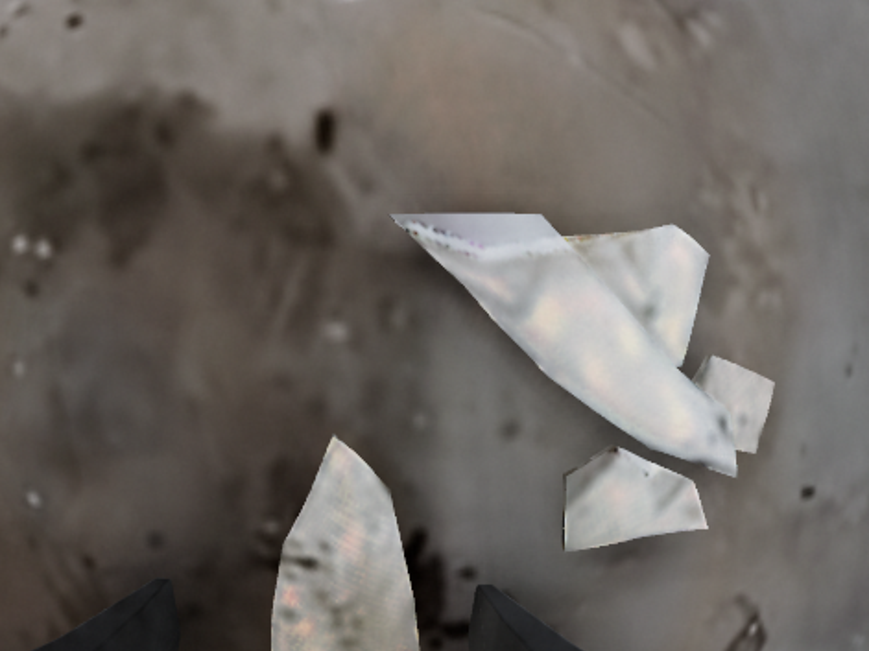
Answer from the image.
left or right from the jaws to the square shard seen at 751,410: Right
the narrow white shard seen at 668,408 distance from fingertips: 7.2 centimeters
estimated depth of the square shard seen at 751,410: 10.5 centimeters
TCP to the white shard seen at 666,264 along tool axis: 1.3 centimeters
Up/down (gripper camera) from the gripper axis to the white shard seen at 666,264: Up
lens-to-point 604,404 distance: 10.3 centimeters
